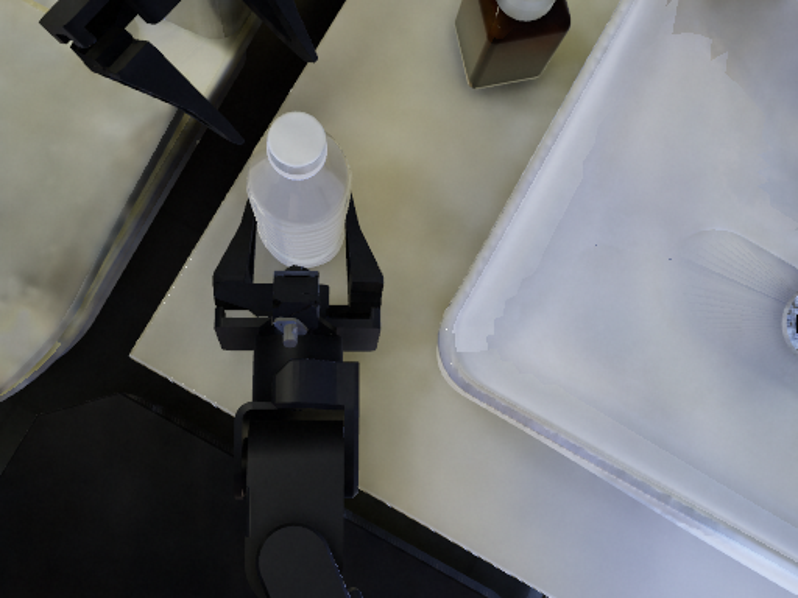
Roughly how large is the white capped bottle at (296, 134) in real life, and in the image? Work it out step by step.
True size ≈ 3.2 cm
Edges: (296, 112), (296, 174)
Size in the image = 174 − 112 = 62 px
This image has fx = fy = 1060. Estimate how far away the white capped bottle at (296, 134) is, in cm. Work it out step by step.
Distance from the camera = focal length × true size / size in the image = 1060 × 3.2 / 62 = 54.7 cm
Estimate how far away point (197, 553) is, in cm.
108.2
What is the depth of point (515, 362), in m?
0.717
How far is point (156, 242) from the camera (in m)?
1.371
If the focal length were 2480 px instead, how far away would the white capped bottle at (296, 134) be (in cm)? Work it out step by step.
Distance from the camera = focal length × true size / size in the image = 2480 × 3.2 / 62 = 128.0 cm
